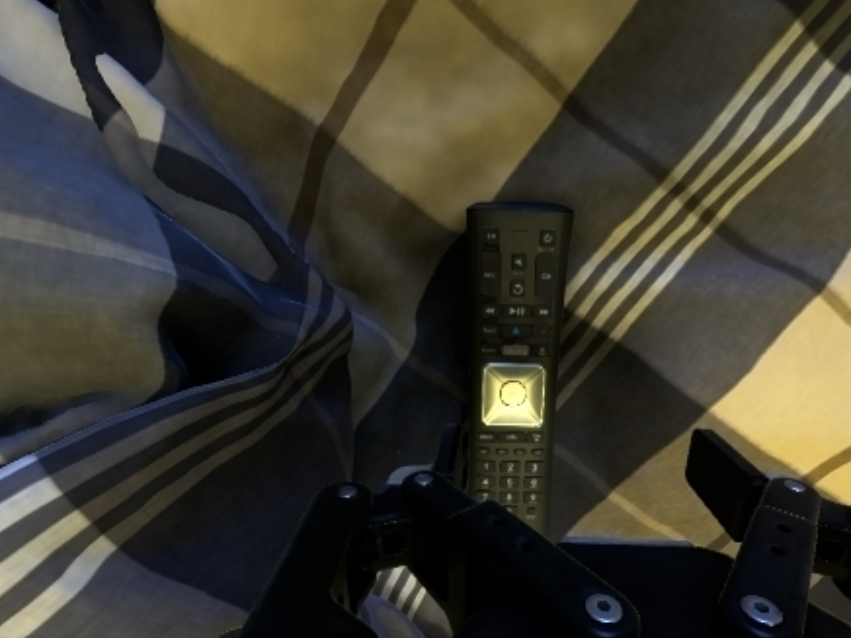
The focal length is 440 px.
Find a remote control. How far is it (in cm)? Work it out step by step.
Pixel: (504, 432)
Endpoints: (468, 369), (557, 369)
Size in pixels = 557 - 468 = 89 px
Real size ≈ 4.6 cm
Distance = focal length * real size / size in pixels = 440 * 4.6 / 89 = 22.7 cm
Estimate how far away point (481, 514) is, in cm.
9.3
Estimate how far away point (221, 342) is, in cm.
13.9
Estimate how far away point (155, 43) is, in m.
0.17
